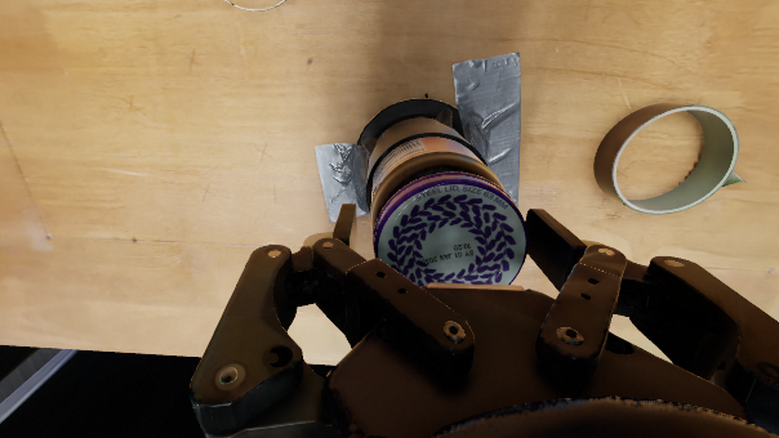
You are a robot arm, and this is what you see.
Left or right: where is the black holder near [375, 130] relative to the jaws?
left
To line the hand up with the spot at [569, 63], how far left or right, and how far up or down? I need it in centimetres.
10.7 centimeters right and 7.7 centimeters up
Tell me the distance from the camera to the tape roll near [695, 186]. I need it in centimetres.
24.1 centimeters
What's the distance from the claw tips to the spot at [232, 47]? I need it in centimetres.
19.5 centimeters
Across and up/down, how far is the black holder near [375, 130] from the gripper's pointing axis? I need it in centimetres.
3.4 centimeters left and 2.8 centimeters up
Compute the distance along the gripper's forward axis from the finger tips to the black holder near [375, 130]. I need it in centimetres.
9.2 centimeters
